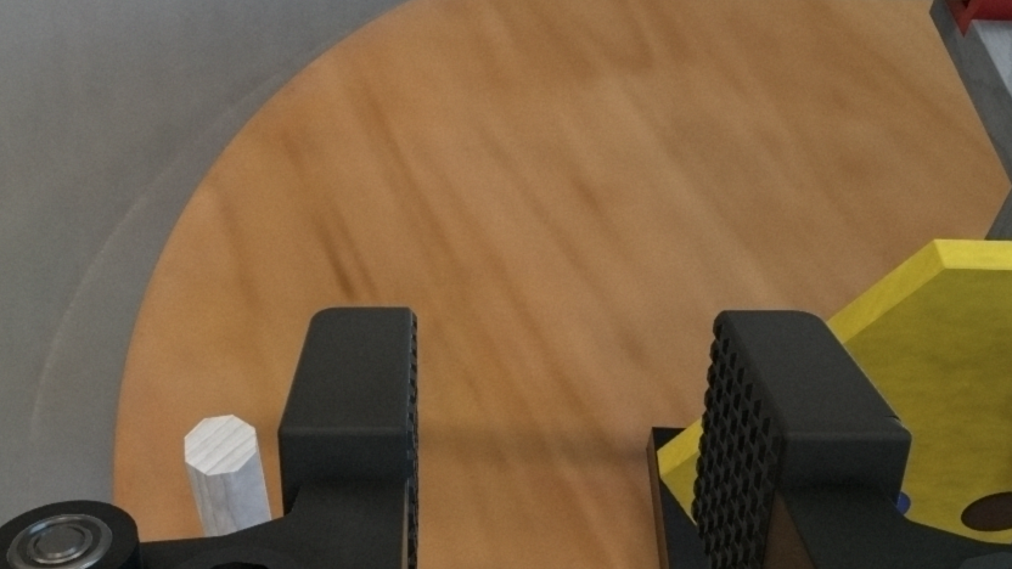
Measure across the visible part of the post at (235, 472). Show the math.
Real size ≈ 1.6 cm
Edges: (189, 481), (262, 468)
Apparent size = √((262 - 189)² + (481 - 468)²) = 74 px
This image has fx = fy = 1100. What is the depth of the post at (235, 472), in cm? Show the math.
Distance from the camera = focal length · real size / apparent size = 1100 · 1.6 / 74 = 23.8 cm
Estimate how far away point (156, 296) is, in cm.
38.9
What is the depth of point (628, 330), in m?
0.38
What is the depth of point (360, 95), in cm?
46.9
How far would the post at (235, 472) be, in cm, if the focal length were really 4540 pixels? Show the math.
Distance from the camera = focal length · real size / apparent size = 4540 · 1.6 / 74 = 98.2 cm
